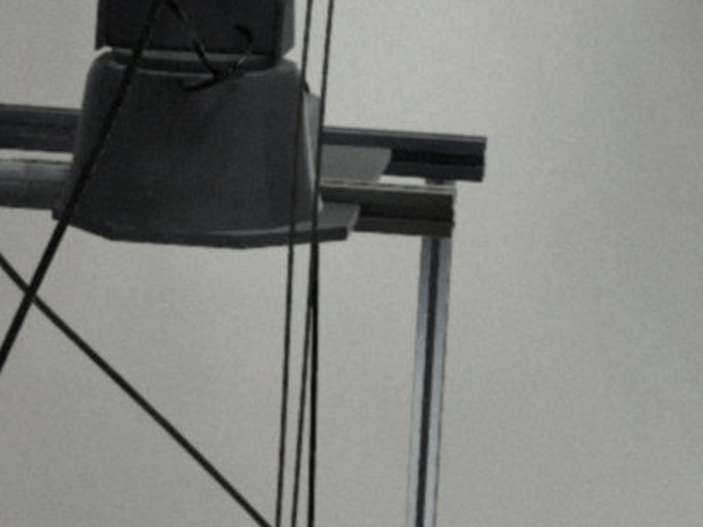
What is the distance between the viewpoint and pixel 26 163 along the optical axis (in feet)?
4.216

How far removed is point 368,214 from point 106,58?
13.3cm

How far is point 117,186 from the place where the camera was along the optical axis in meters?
1.215

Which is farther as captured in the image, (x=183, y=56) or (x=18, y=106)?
(x=18, y=106)

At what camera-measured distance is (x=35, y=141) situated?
4.701ft

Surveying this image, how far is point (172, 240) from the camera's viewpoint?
1205 mm

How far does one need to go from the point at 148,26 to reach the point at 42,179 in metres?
0.547

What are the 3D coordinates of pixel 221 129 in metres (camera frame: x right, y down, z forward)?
(-0.053, -0.055, 1.206)

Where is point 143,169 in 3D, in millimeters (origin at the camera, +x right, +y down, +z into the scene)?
(-86, -39, 1207)

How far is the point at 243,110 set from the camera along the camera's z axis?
120.9 cm

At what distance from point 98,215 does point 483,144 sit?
25.5cm

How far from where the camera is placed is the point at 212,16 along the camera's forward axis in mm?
1227

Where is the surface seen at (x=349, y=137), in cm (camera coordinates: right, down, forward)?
(-0.1, -6.0, 141.4)

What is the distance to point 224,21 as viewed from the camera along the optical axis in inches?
48.29

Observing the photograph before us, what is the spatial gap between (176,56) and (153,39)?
17mm

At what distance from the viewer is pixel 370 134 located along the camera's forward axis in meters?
1.413

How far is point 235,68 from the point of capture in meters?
1.177

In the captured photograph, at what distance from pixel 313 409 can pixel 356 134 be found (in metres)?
0.157

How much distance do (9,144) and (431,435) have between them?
25.1cm
